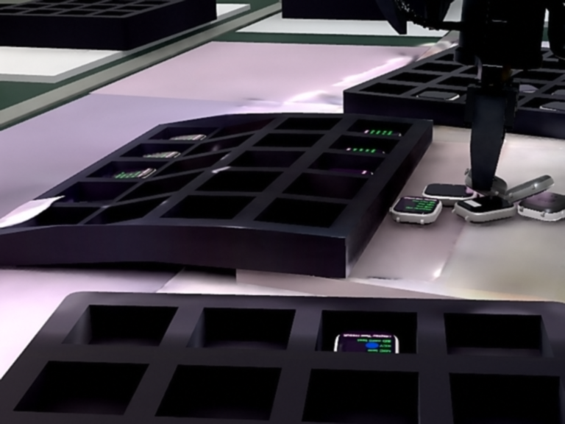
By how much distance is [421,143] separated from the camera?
0.977m

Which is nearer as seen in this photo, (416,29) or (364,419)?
(364,419)

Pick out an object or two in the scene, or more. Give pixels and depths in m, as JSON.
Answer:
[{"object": "black watch tray", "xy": [258, 224], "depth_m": 0.717}]

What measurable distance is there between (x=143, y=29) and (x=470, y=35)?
1.006m

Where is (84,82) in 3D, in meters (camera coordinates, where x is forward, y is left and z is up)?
(1.482, 0.298, 0.195)

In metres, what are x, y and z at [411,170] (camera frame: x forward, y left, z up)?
(0.930, -0.122, 0.039)

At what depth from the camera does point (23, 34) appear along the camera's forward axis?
1.733 meters

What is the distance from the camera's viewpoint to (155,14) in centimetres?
175.6

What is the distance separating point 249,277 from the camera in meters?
0.731

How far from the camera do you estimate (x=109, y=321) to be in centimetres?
60.6

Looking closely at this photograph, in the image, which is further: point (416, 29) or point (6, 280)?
point (416, 29)

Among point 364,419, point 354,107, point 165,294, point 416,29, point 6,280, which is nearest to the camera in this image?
point 364,419

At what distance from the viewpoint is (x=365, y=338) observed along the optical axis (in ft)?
1.875

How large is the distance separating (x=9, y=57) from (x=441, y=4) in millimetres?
910

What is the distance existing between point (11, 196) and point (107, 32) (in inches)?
30.23

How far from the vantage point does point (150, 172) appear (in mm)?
940

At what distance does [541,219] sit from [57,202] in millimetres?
419

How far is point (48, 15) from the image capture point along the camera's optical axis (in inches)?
67.51
